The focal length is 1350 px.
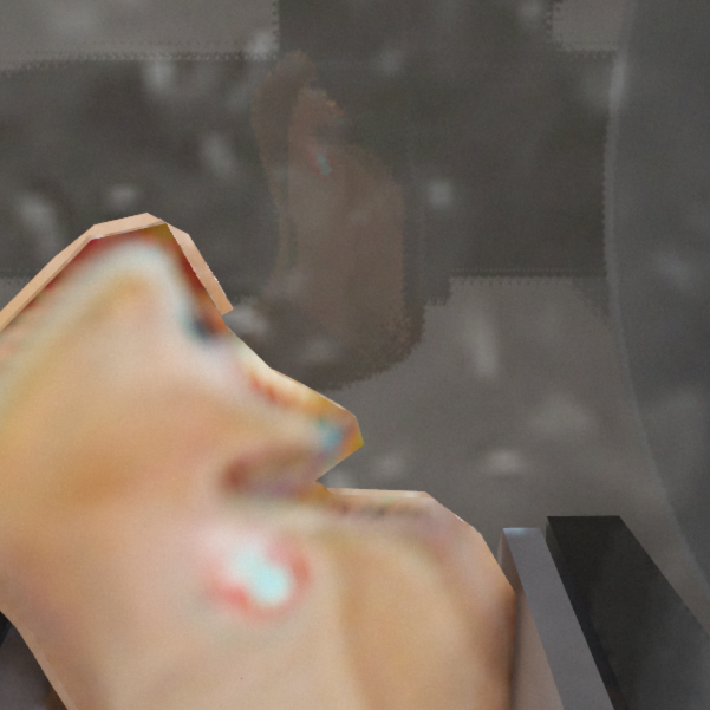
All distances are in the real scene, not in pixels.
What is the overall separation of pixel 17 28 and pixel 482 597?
0.086 metres

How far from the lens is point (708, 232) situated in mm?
135

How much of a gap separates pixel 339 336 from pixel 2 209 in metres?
0.036

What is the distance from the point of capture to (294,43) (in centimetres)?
13.0

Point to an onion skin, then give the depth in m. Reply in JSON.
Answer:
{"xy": [208, 644], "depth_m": 0.058}

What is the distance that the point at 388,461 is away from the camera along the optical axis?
141 millimetres

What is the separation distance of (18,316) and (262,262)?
0.291 feet

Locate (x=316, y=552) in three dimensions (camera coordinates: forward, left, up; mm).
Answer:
(59, 2, -9)

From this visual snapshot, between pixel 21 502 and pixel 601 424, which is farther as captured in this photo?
pixel 601 424

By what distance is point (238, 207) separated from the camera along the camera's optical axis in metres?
0.134

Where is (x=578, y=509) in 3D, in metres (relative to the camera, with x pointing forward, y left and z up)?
(0.143, -0.024, -0.016)

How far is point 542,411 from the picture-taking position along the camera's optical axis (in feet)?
0.459

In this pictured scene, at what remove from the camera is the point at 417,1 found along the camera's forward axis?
12.9cm

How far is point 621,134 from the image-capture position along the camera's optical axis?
0.133 m

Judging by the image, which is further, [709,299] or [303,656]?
[709,299]

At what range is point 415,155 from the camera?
0.133 m
